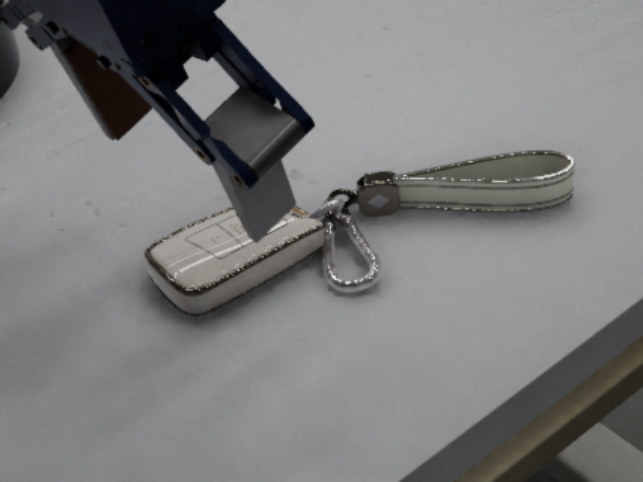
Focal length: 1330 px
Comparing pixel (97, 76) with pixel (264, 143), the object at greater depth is pixel (97, 76).
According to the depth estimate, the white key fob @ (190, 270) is 53.0 centimeters from the camera.
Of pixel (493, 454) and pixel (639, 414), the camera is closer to pixel (493, 454).
